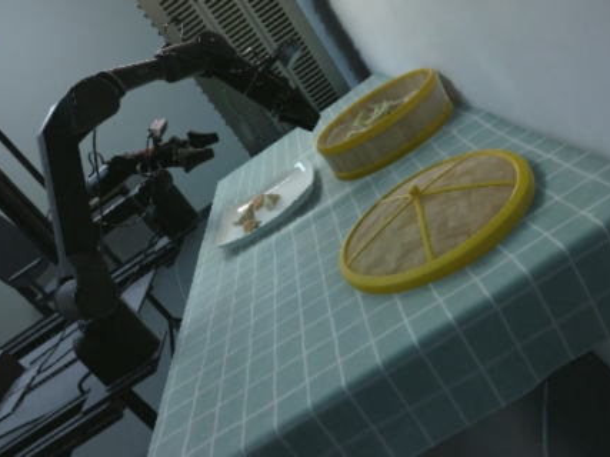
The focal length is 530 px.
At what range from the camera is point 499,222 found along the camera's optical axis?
53.7 cm

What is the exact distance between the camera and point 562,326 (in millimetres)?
489

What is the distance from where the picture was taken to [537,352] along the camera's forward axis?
19.50 inches

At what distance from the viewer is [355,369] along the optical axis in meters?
0.511

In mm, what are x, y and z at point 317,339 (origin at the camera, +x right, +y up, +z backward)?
(15, -124, -594)

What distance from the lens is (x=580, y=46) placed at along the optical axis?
0.459 meters

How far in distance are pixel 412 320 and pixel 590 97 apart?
0.274m

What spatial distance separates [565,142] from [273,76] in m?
0.539

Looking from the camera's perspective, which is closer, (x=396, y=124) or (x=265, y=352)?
(x=265, y=352)

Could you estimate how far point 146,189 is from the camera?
1.278 meters

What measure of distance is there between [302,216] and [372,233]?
0.308 m

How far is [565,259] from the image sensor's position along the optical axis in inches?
18.46

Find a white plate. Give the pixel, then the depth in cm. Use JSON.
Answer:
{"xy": [297, 190], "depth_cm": 108.0}

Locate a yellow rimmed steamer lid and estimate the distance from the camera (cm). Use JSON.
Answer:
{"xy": [450, 196], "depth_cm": 60.8}

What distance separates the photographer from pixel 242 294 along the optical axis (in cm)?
82.9

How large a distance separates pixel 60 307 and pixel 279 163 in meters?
0.745

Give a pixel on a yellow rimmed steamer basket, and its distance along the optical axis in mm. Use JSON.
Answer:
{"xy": [347, 153], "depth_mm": 922}

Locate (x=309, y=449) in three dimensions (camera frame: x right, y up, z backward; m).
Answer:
(0.004, -0.214, -0.517)

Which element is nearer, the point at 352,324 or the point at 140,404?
the point at 352,324

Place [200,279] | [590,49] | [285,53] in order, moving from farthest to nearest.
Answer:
[200,279] > [285,53] > [590,49]
